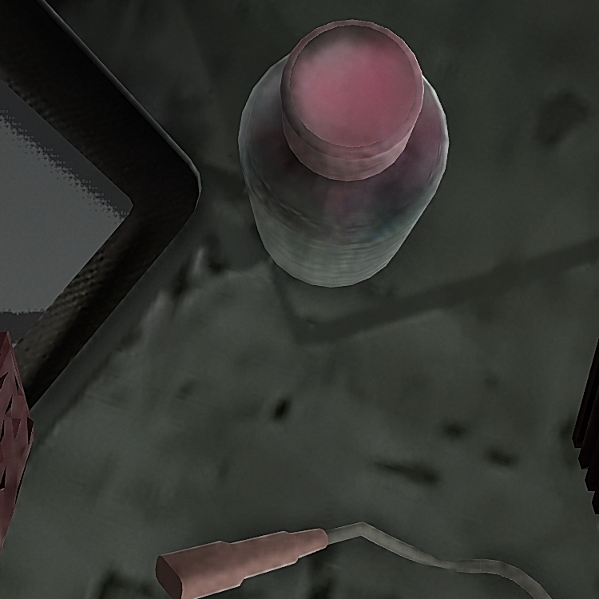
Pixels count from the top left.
1. Is the surface at (271, 172) further back in the scene than the surface at (89, 272)?
nope
2. Where along the depth axis is the cable at (212, 569), counting from the camera?
Close to 207 mm.
3. In this picture, how far from the camera is the surface at (399, 44)?
Close to 149 mm.
4. Who's farther from the camera here, the surface at (102, 303) or the surface at (370, 43)?
Probably the surface at (102, 303).
5. From where this photo was taken, how far away is the surface at (94, 188)?
It's about 220 mm away.
6. need distance the surface at (329, 76) to the cable at (212, 569)
They're about 113 mm apart.
7. Tell me how far into the scene the surface at (329, 76) sits, measured from the camera.
The depth is 149 mm.
